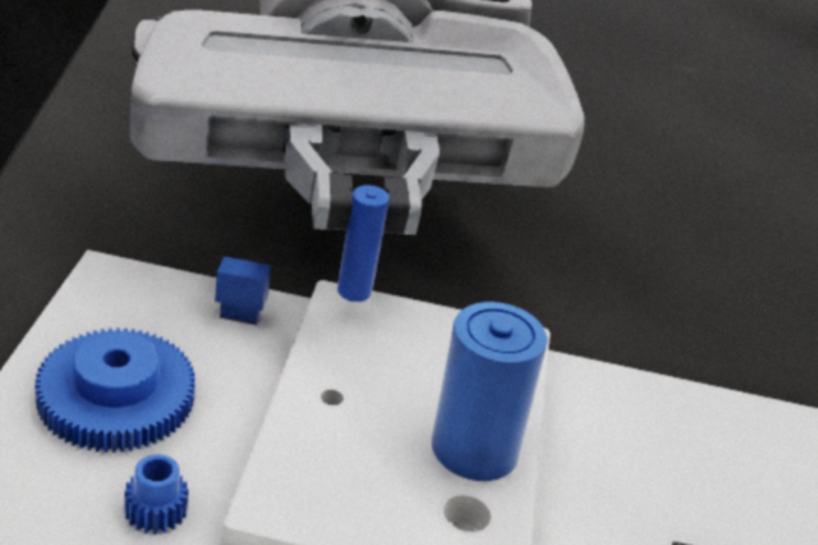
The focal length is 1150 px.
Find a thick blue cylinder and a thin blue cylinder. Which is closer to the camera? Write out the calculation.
Thick blue cylinder: at (500, 387), depth ~ 39.8 cm
Thin blue cylinder: at (367, 213), depth ~ 46.0 cm
Depths: 39.8 < 46.0
Closer to the camera: thick blue cylinder
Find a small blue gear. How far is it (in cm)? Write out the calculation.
Location: (160, 501)
Endpoints: (156, 453), (156, 534)
Apparent size = 534 - 453 = 81 px
True size ~ 2.8 cm
Depth = focal length * true size / apparent size = 1150 * 2.8 / 81 = 39.8 cm
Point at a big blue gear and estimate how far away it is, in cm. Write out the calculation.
Location: (99, 410)
Endpoints: (35, 390), (194, 390)
Apparent size = 194 - 35 = 159 px
True size ~ 6.1 cm
Depth = focal length * true size / apparent size = 1150 * 6.1 / 159 = 44.1 cm
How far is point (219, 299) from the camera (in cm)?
50.2
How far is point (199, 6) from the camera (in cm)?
81.7
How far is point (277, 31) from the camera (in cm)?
53.0
